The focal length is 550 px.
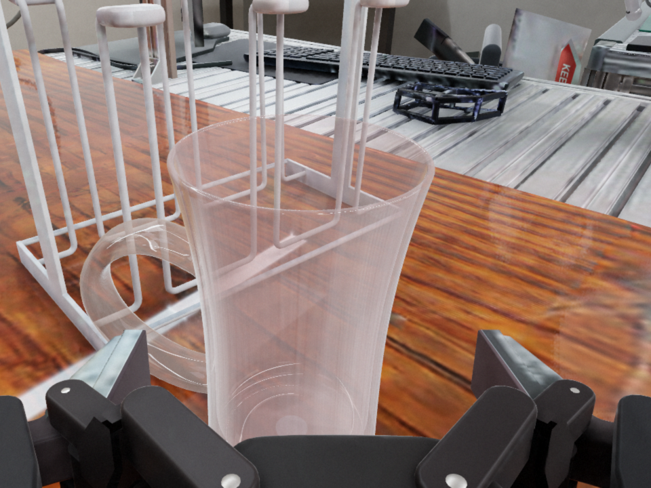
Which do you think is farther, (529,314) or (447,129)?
(447,129)

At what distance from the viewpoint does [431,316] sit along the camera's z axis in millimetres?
321

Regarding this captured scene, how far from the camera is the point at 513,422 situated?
9.3 cm

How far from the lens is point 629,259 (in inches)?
15.40

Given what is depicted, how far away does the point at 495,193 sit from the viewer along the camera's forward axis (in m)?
0.475

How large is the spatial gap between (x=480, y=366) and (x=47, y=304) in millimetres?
254

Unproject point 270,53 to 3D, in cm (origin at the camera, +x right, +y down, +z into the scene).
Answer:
(-8.5, -29.0, 83.3)

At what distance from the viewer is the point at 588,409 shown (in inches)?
4.69

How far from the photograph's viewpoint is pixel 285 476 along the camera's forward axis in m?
0.081

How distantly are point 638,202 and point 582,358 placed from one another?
238 millimetres

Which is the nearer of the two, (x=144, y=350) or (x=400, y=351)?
(x=144, y=350)

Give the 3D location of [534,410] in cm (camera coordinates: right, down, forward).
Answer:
(3.6, 2.9, 9.7)

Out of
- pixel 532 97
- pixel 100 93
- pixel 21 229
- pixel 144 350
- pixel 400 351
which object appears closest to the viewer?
pixel 144 350

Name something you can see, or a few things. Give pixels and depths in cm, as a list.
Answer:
- clear cup (305, 264): 15.1 cm
- white cup rack (10, 93): 24.2 cm

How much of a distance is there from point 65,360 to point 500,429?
24.2cm

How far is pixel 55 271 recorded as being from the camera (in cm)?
28.6

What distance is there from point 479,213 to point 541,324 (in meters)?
0.138

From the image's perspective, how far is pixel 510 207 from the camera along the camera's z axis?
454mm
